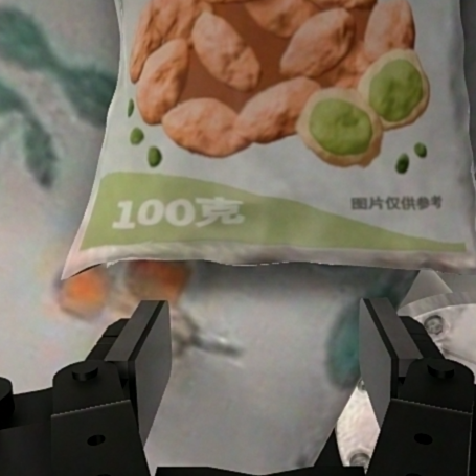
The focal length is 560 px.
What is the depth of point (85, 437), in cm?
8.1
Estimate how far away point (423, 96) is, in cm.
13.7
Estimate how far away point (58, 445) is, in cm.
7.9
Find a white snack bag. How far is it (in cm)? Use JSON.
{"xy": [309, 49], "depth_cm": 12.2}
